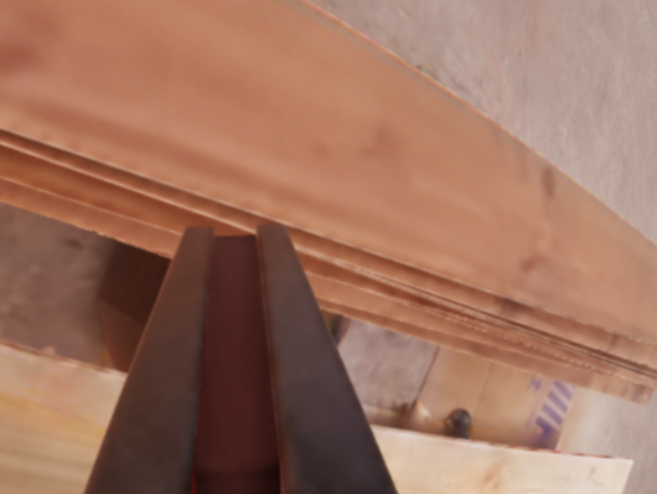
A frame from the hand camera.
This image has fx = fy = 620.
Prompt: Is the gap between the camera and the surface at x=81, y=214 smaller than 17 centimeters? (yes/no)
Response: no

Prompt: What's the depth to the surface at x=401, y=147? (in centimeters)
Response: 24.4

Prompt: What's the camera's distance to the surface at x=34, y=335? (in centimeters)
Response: 80.9

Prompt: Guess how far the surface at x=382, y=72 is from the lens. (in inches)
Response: 9.2

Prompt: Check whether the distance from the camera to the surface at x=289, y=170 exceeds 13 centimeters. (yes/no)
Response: yes

